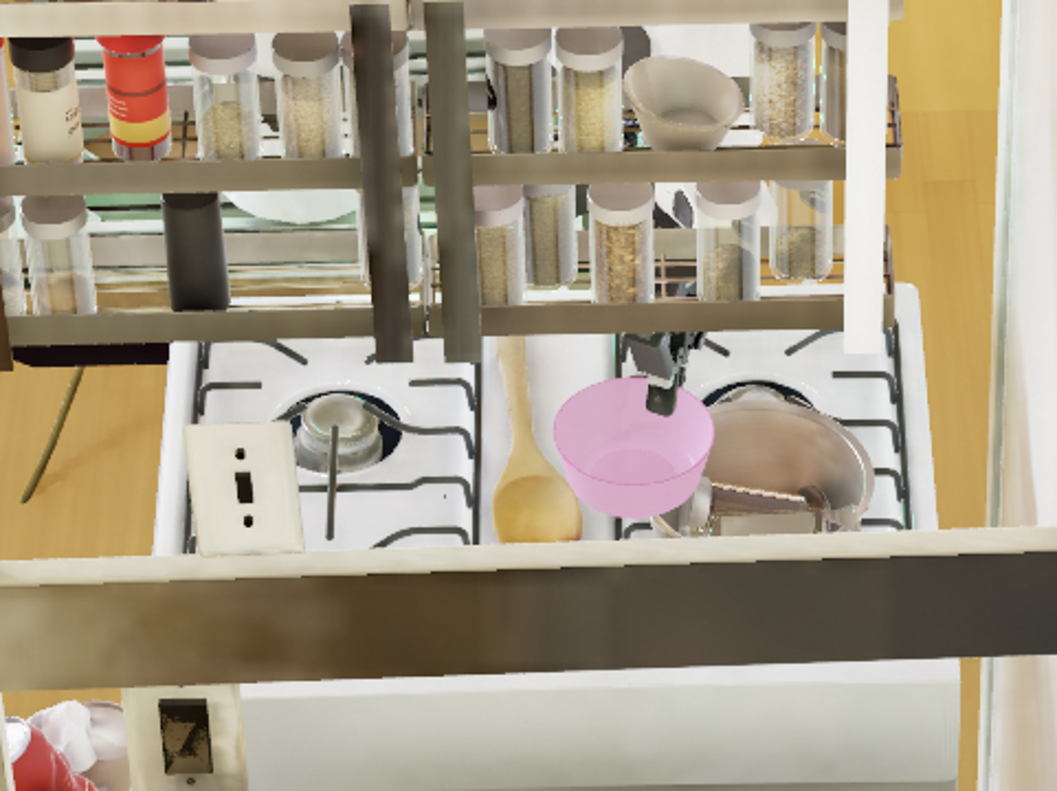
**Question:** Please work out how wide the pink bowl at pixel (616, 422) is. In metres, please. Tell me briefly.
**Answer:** 0.11 meters wide.

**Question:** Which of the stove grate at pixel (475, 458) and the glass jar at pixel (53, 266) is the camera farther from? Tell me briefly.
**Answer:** Farther: the stove grate

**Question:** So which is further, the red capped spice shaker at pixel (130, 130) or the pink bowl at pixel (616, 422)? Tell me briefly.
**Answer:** It's the pink bowl.

